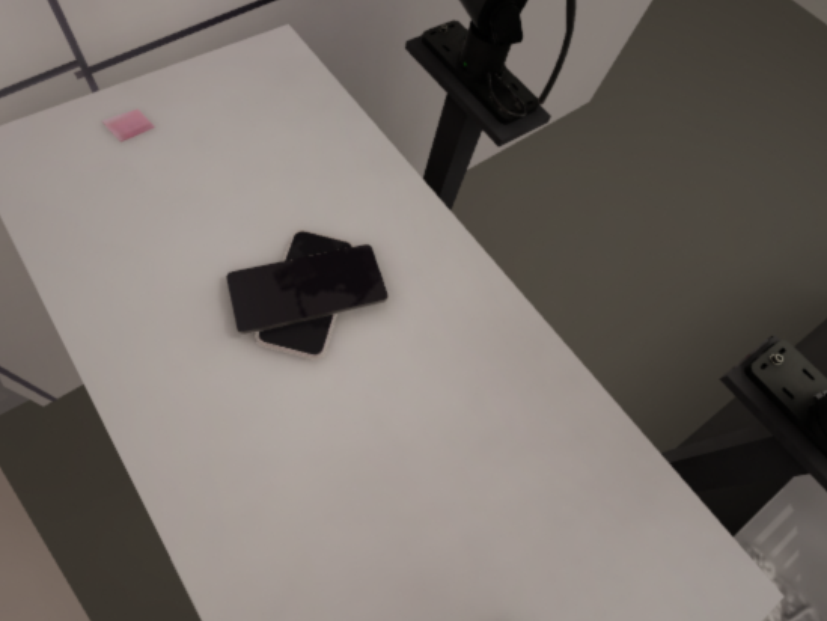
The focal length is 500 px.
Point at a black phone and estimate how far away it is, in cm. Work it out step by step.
Pixel: (253, 306)
Opposite edges: (232, 304), (380, 271)
Size in pixels = √((380 − 232)² + (304 − 271)²) = 152 px
Real size ≈ 16.6 cm
Distance from the camera = focal length × real size ÷ size in pixels = 500 × 16.6 ÷ 152 = 54.6 cm
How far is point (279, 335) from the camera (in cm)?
52.9
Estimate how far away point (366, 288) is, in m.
0.551
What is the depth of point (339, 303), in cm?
54.0
